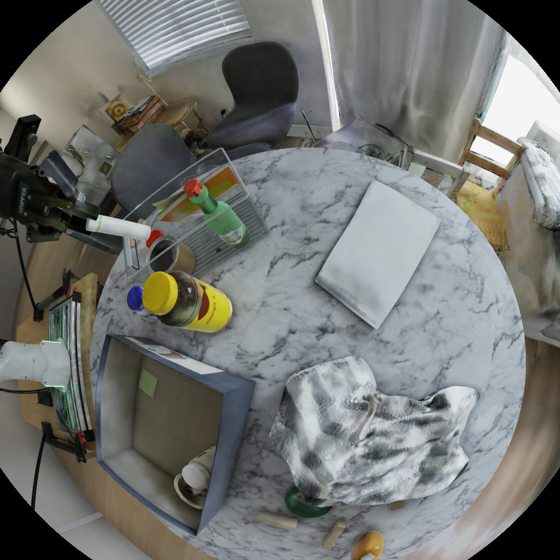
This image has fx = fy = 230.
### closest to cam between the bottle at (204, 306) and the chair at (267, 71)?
The bottle

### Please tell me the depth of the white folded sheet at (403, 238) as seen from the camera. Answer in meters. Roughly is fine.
0.36 m

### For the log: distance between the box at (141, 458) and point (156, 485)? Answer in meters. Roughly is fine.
0.10 m

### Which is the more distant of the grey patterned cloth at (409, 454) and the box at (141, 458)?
The box

